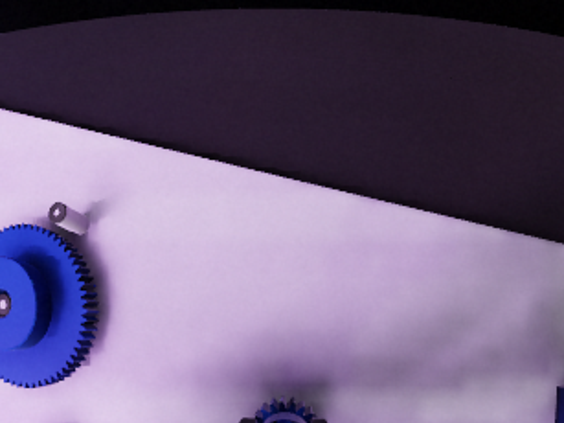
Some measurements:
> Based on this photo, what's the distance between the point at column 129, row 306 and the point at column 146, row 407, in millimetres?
37 millimetres
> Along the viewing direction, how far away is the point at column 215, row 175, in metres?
0.150 metres
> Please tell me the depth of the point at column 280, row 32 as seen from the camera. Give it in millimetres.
173 millimetres
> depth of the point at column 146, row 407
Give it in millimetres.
129 millimetres
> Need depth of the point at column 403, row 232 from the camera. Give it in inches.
5.6 inches
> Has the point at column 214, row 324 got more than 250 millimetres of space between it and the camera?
No
